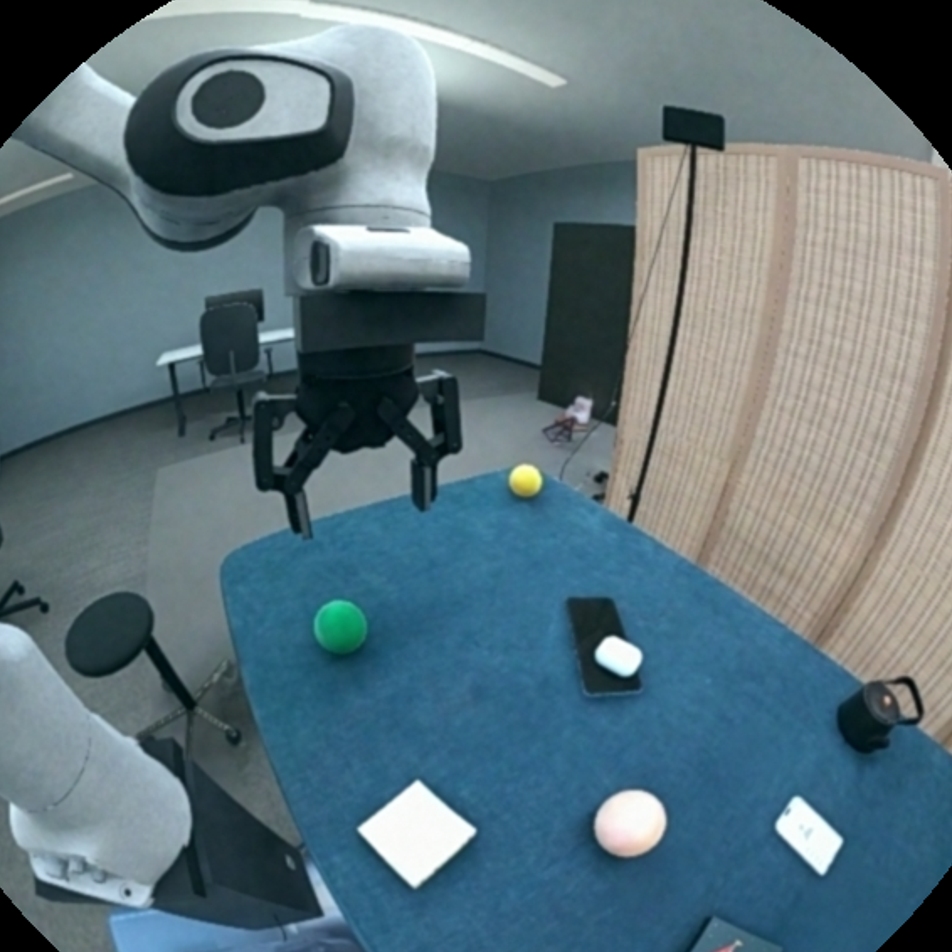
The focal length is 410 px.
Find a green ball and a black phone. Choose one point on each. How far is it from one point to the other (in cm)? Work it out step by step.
Green ball: pixel (350, 628), depth ≈ 43.8 cm
Black phone: pixel (582, 613), depth ≈ 53.2 cm
Offset across the image ≈ 28.7 cm
Depth offset = 53.2 − 43.8 = 9.4 cm
Total distance = √(offset across the image² + depth offset²) = √(28.7² + 9.4²) = 30.2 cm
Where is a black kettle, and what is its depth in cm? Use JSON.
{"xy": [860, 725], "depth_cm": 30.3}
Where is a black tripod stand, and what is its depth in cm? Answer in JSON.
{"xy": [714, 135], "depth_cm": 54.5}
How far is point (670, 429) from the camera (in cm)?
123.9
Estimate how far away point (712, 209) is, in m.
0.807
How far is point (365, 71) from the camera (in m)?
0.113
